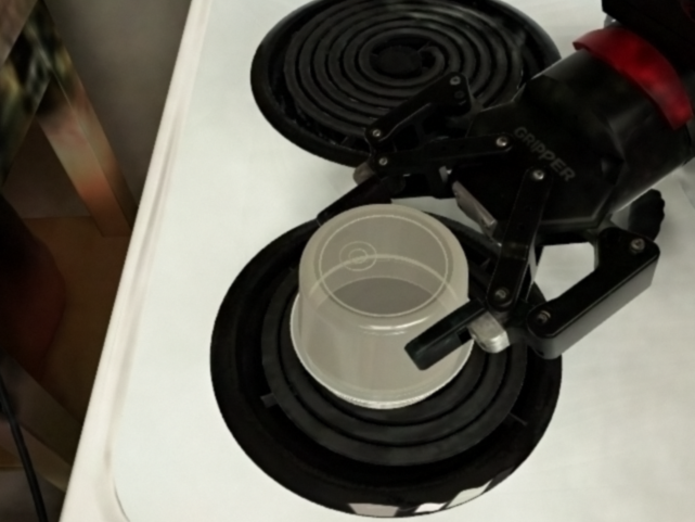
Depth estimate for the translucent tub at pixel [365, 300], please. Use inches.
10.1 inches
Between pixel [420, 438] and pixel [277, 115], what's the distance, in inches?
10.5 inches
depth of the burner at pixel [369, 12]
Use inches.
20.2 inches
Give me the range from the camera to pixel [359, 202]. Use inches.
11.7 inches
